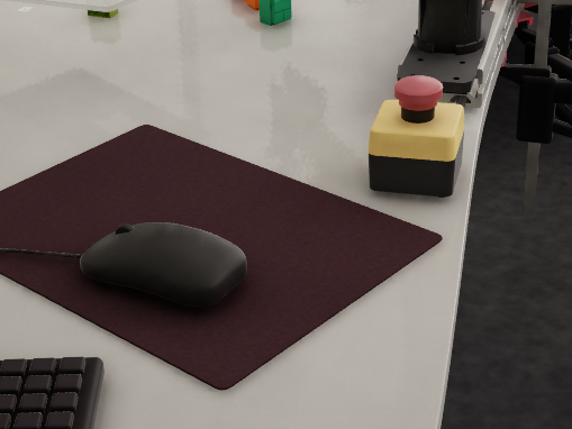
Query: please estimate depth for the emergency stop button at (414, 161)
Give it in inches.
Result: I'd estimate 38.4 in.
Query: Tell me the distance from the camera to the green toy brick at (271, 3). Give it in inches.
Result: Maybe 53.4 in.
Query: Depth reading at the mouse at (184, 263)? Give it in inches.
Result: It's about 33.1 in away.
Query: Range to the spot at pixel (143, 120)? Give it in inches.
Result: The camera is 45.3 in from the spot at pixel (143, 120).
